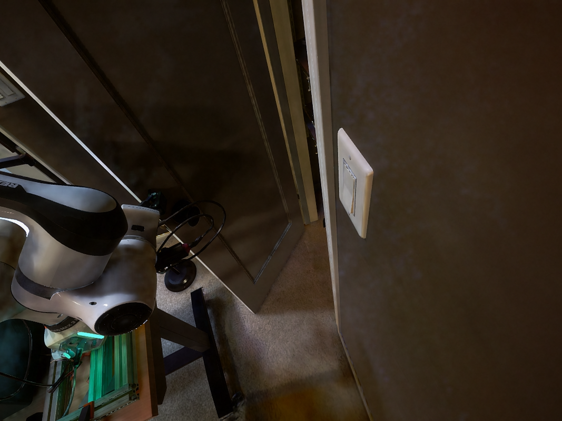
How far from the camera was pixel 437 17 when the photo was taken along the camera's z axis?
0.372 ft

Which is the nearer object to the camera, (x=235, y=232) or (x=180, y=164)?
(x=180, y=164)

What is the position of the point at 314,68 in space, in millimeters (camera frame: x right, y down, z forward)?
(33, -145, 264)

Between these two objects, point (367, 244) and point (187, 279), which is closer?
point (367, 244)

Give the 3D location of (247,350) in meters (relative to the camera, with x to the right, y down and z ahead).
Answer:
(-0.177, 0.709, 1.277)

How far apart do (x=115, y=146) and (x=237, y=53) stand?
0.444m

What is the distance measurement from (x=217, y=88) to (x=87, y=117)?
35.5 centimetres

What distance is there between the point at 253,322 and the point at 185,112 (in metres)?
1.121

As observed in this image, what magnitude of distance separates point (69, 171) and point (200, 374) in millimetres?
1230

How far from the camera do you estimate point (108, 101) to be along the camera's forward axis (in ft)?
1.496

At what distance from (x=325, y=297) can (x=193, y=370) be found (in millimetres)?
775

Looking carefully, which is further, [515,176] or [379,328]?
[379,328]

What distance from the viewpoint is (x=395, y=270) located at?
0.259 metres

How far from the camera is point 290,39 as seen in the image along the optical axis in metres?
0.828

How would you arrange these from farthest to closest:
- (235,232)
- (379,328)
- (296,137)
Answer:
(296,137) > (235,232) > (379,328)

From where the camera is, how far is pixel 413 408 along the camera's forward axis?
0.369 m

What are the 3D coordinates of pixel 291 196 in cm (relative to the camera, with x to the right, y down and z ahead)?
(4.3, -7.1, 130.3)

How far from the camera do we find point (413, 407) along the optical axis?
0.363 m

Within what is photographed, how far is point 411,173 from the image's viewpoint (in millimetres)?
174

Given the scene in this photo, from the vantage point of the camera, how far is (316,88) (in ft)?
0.915

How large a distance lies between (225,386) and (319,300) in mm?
601

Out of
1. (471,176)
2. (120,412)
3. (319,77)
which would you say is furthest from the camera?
(120,412)

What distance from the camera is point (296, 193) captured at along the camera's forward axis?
1354mm
